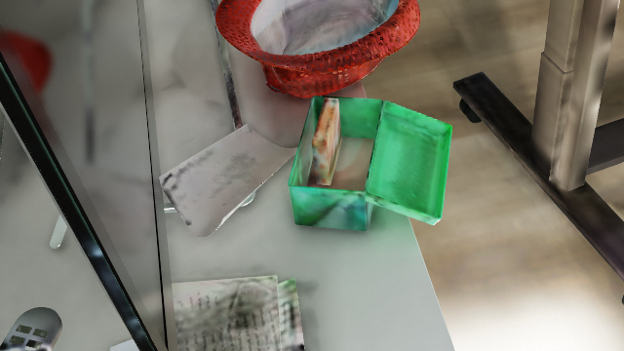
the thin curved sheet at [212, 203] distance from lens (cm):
89.6
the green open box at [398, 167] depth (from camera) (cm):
88.1
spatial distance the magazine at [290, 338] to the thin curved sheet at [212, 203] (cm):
18.5
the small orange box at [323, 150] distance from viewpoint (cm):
87.9
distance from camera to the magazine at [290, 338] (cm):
79.2
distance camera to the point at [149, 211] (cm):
78.6
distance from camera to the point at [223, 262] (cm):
86.7
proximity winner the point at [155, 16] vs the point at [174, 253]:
point at [174, 253]
